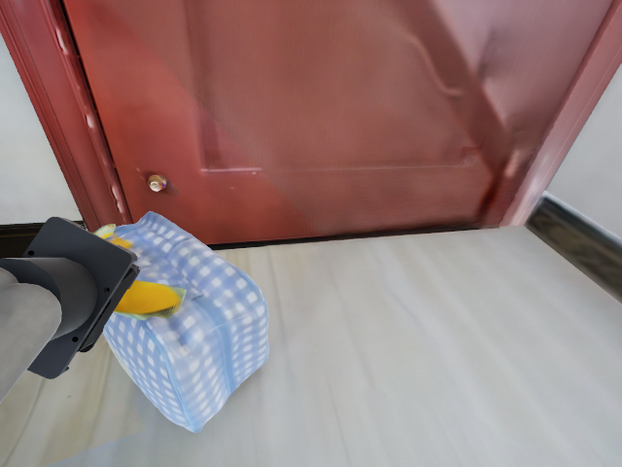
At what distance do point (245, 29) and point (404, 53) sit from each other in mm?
273

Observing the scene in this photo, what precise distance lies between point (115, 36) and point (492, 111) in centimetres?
68.9

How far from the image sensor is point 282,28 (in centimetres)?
48.1

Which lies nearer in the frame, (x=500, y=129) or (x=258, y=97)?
(x=258, y=97)

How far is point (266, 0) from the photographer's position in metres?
0.46

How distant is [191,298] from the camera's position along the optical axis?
12.92 inches

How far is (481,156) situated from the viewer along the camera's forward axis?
70.4 cm

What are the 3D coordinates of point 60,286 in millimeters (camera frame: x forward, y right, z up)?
(189, -153, -32)

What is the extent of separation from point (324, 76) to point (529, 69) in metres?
0.41

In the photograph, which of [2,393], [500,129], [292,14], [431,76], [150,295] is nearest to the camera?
[2,393]

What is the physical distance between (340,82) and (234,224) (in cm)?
35.3

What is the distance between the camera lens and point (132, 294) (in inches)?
11.69

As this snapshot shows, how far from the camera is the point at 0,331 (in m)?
0.15

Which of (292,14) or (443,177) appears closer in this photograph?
(292,14)

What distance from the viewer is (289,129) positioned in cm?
57.7

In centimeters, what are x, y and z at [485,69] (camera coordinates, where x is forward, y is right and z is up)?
(58.8, 33.2, 31.2)

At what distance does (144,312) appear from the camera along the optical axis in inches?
11.83

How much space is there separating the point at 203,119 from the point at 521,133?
67.5 cm

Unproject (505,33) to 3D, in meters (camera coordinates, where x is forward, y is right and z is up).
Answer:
(0.557, 0.351, 0.360)

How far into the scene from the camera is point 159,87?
0.49 metres

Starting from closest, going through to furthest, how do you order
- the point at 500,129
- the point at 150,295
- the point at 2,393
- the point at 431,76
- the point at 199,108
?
the point at 2,393 → the point at 150,295 → the point at 199,108 → the point at 431,76 → the point at 500,129

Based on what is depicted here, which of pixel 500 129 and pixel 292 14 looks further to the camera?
pixel 500 129

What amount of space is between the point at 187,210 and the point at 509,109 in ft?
2.31
